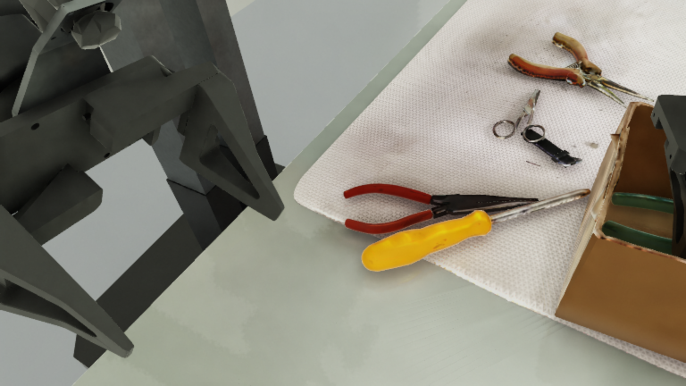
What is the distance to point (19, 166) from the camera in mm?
223

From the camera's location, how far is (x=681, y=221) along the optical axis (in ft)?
1.03

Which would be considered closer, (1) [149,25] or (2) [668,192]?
(2) [668,192]

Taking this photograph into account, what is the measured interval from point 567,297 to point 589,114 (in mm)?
237

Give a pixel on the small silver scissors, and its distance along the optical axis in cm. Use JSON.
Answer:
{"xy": [530, 110], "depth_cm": 48.7}

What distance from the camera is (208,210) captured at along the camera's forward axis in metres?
0.72

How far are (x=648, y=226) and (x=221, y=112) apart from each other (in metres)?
0.33

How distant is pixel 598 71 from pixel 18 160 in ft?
1.69

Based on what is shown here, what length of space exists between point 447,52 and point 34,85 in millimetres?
474

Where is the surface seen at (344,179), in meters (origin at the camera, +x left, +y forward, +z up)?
(-0.001, 0.456, 0.013)

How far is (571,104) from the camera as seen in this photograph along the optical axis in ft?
1.62

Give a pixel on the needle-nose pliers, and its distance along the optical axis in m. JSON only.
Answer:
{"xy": [532, 69], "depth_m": 0.523}

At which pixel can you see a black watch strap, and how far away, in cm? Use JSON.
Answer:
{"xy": [564, 160], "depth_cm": 43.4}

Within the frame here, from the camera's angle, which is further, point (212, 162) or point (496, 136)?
point (496, 136)

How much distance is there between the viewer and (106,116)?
223 millimetres

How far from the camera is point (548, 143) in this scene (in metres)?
0.45

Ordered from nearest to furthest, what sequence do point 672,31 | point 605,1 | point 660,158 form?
point 660,158 → point 672,31 → point 605,1

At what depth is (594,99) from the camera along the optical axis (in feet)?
1.63

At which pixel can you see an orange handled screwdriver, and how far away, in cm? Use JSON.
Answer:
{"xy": [400, 254], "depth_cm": 36.6}

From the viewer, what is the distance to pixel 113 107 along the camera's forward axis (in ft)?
0.74

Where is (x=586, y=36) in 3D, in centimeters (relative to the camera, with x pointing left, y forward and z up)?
(-28.5, 57.7, 18.3)
